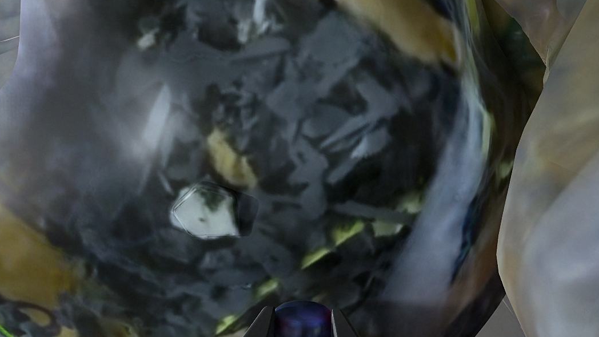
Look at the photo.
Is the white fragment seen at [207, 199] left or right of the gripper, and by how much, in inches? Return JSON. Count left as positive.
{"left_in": 1.1}
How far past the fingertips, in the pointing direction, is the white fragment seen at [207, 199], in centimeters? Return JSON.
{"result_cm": 0.9}
